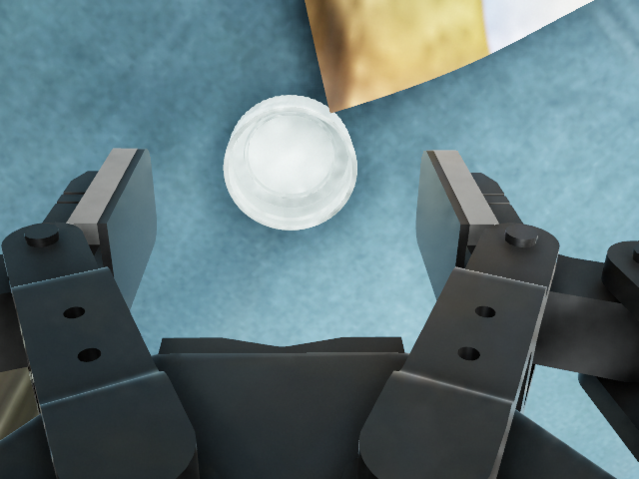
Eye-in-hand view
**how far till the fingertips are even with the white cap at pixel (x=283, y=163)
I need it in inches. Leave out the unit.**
1.4

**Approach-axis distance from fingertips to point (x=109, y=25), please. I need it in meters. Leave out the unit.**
0.036

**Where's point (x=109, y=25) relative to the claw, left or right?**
left

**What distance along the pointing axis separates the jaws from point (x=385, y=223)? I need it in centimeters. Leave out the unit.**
3.7

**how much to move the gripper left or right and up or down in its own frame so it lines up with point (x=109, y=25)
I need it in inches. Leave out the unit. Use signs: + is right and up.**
-1.7, 1.1

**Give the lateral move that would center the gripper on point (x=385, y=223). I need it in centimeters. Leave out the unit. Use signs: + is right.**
2.7

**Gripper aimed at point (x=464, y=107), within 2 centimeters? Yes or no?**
No.

